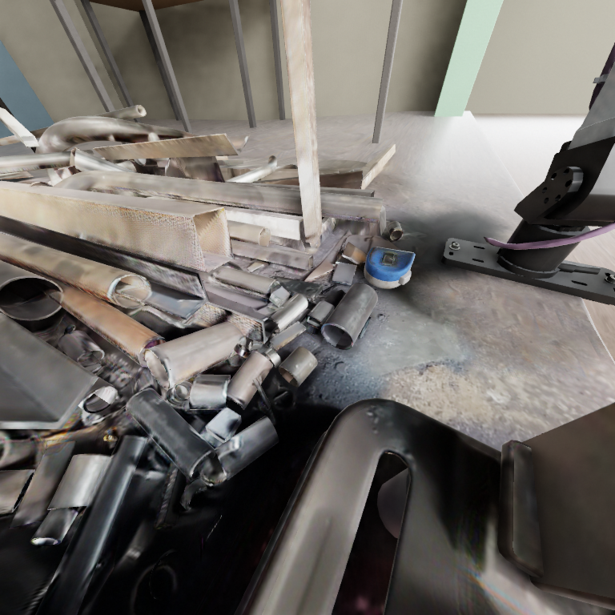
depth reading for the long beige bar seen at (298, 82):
22.9 centimetres
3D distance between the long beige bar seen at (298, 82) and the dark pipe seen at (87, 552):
40.0 centimetres
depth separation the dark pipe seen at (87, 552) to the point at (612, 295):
13.7 centimetres
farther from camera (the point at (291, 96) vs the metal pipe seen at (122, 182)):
the metal pipe seen at (122, 182)
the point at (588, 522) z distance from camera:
6.7 centimetres
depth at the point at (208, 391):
17.5 centimetres
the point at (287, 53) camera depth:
22.0 centimetres
